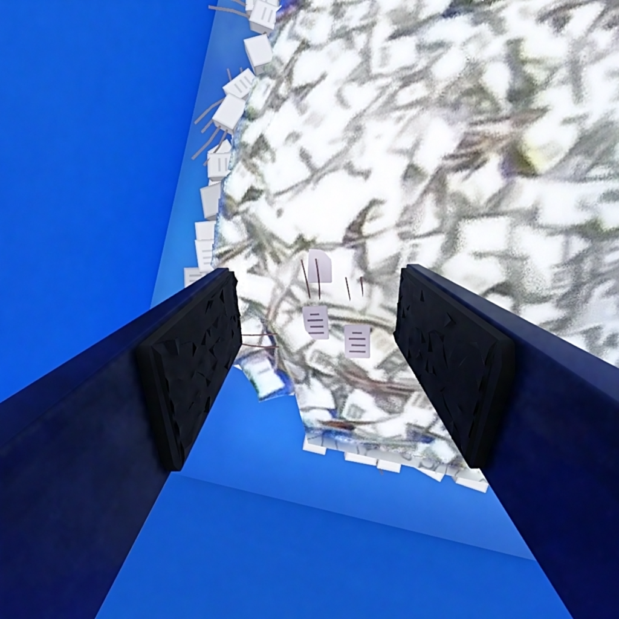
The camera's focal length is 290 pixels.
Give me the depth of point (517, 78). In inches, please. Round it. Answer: around 5 in
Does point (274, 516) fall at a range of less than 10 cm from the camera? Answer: no
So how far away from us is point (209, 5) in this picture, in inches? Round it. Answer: around 5 in
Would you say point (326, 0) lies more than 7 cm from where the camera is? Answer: yes
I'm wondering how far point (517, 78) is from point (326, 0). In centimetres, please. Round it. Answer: around 9 cm
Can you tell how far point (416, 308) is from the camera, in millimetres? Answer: around 74 mm
